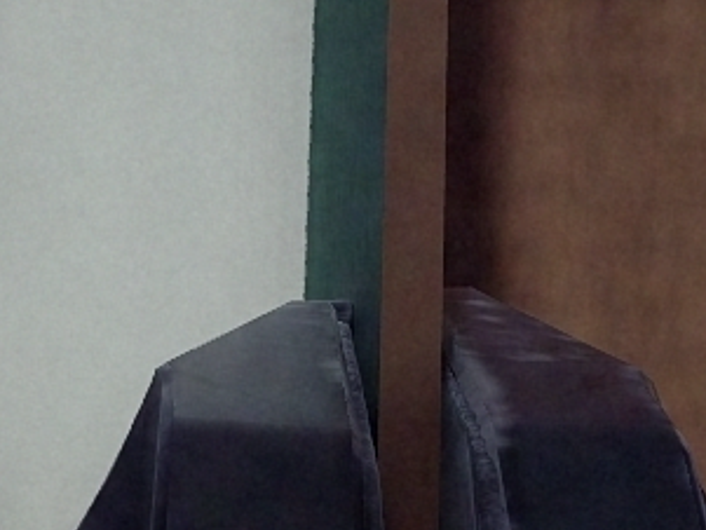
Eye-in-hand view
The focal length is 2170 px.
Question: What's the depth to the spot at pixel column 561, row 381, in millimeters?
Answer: Depth: 87 millimeters.

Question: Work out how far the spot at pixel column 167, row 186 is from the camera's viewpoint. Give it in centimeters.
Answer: Somewhere near 19.6 centimeters.

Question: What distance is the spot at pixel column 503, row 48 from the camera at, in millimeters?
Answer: Somewhere near 198 millimeters.

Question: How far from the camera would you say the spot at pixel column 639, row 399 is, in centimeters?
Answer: 8.4 centimeters.

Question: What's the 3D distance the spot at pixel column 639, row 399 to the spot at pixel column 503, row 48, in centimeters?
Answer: Roughly 11.7 centimeters.

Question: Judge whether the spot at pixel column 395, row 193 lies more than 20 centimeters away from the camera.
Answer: Nope

